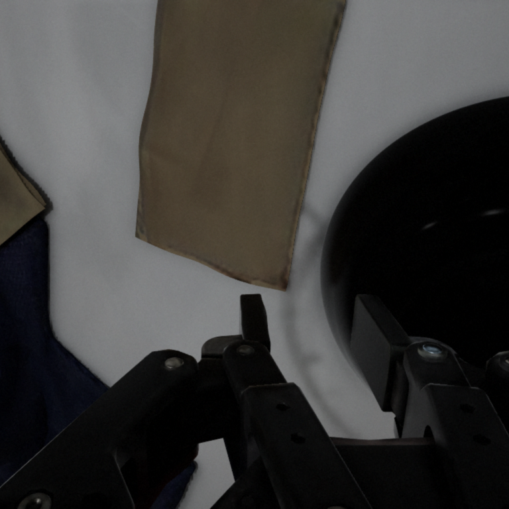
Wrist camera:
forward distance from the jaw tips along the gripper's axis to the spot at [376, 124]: 0.099 meters.
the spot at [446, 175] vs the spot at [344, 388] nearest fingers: The spot at [446, 175].
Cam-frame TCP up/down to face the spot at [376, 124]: Up.
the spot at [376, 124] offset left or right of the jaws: Right by 0.049 meters.
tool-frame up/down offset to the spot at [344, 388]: Down by 0.105 meters.
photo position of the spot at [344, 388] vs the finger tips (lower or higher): Lower.
